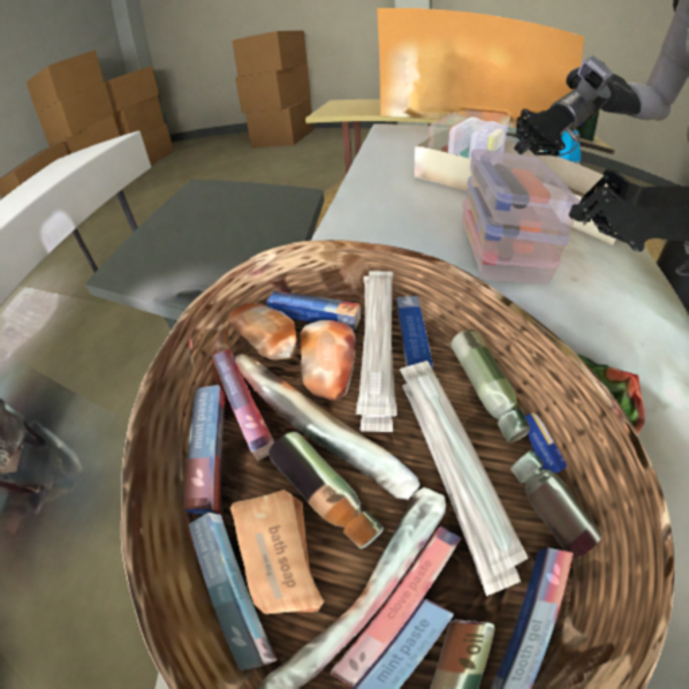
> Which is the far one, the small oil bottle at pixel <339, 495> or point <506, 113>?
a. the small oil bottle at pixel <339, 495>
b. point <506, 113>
b
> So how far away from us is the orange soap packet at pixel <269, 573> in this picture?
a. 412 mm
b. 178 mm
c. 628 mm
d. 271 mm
b
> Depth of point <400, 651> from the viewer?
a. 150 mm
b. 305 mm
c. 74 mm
a
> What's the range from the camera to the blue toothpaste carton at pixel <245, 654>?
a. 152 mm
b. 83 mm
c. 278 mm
a
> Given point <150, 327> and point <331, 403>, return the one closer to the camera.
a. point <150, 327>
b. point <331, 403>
b
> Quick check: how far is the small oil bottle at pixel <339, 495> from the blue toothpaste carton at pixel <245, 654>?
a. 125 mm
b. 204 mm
a
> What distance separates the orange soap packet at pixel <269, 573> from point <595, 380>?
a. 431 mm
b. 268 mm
b
